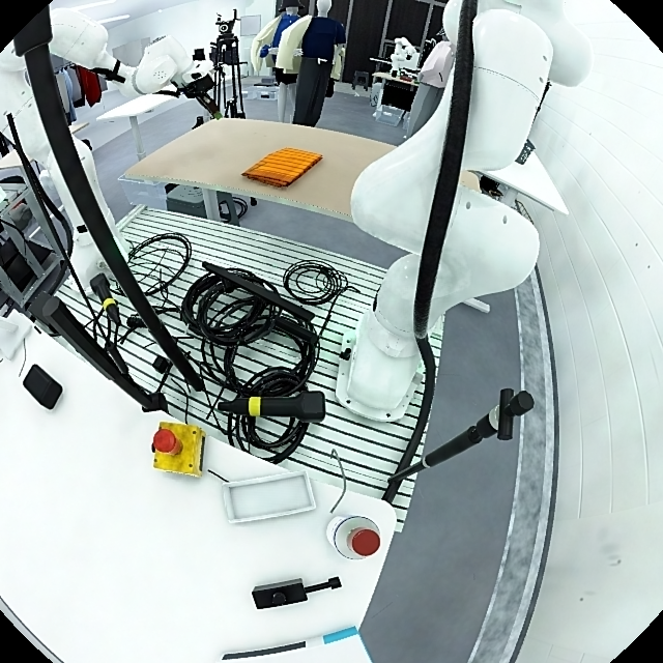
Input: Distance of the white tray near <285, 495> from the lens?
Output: I'd estimate 393 mm.
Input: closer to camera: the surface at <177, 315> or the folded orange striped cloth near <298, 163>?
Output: The surface at <177, 315> is in front.
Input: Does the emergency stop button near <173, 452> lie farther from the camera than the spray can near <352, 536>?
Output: yes
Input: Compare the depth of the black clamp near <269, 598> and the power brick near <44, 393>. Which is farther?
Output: Looks like the power brick.
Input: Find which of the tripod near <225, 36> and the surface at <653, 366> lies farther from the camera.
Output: Probably the tripod near <225, 36>.
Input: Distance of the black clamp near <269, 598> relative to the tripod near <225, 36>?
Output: approx 2376 mm
